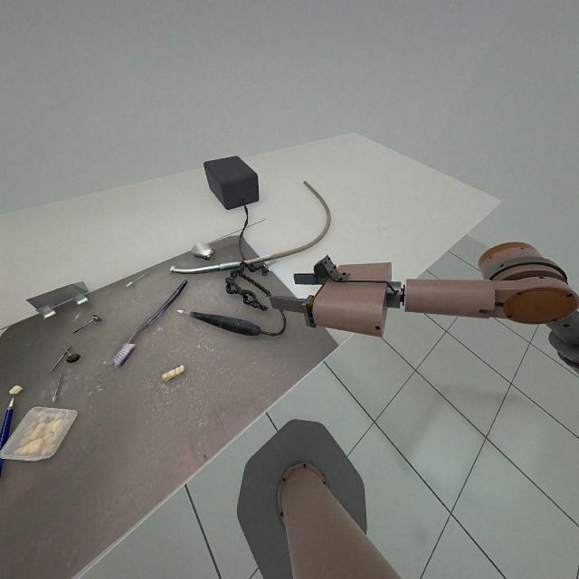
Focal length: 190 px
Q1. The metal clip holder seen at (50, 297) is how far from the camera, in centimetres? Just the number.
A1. 34.7

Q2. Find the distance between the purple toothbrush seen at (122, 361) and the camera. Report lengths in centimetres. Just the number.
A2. 33.1

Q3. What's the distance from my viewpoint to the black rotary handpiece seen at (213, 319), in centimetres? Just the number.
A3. 36.8

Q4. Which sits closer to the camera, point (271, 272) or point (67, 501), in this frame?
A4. point (67, 501)

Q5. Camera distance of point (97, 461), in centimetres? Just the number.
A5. 26.3

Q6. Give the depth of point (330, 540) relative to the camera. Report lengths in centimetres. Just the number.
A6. 35.0

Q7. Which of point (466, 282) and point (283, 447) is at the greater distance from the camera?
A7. point (283, 447)

